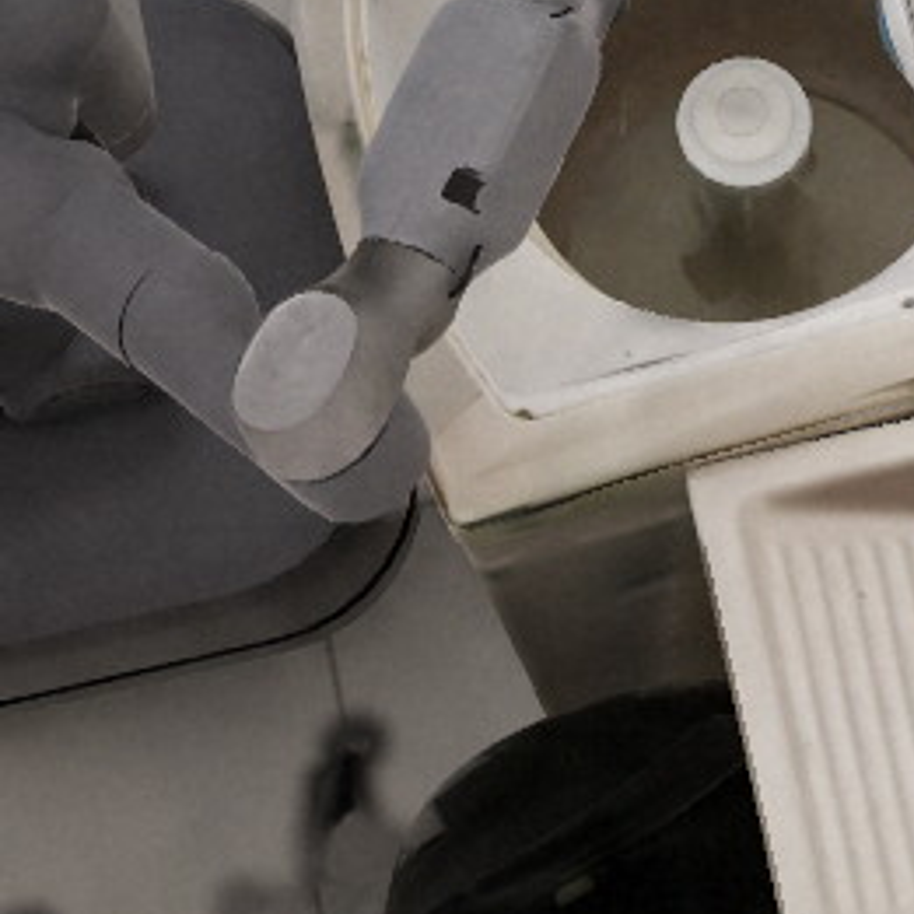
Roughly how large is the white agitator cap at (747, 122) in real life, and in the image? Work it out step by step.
Actual size ≈ 10.0 cm
Edges: (676, 122), (811, 122)
Size in pixels = 811 - 676 = 135 px
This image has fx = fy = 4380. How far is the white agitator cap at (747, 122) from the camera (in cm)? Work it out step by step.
Distance from the camera = focal length × actual size / size in pixels = 4380 × 10.0 / 135 = 324.4 cm
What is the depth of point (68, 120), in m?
2.825
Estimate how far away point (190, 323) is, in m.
2.667
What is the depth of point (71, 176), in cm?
274.9
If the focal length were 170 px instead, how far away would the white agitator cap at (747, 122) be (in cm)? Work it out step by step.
Distance from the camera = focal length × actual size / size in pixels = 170 × 10.0 / 135 = 12.6 cm
